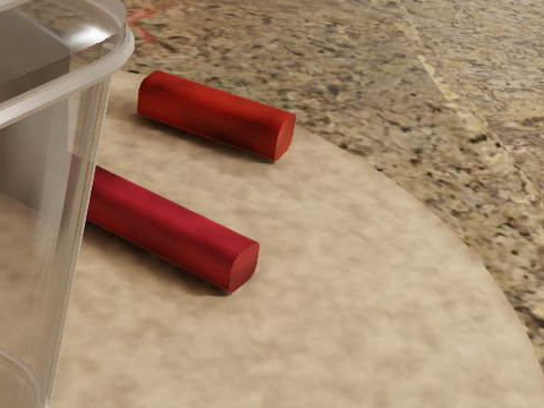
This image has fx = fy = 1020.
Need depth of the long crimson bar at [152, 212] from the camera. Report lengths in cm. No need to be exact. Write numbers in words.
thirty-six centimetres
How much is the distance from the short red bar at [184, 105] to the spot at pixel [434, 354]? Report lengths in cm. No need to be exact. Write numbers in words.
sixteen centimetres
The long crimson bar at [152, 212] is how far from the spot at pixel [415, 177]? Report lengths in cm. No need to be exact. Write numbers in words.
fourteen centimetres
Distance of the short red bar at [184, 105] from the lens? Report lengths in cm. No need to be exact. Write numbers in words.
forty-three centimetres
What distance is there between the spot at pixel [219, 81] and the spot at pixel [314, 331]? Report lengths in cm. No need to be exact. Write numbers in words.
twenty centimetres
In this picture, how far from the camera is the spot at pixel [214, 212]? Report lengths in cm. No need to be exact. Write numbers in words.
thirty-nine centimetres
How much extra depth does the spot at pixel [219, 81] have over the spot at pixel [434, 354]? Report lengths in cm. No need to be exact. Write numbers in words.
sixteen centimetres
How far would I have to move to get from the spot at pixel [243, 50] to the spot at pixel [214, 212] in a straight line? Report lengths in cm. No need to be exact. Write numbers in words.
seventeen centimetres
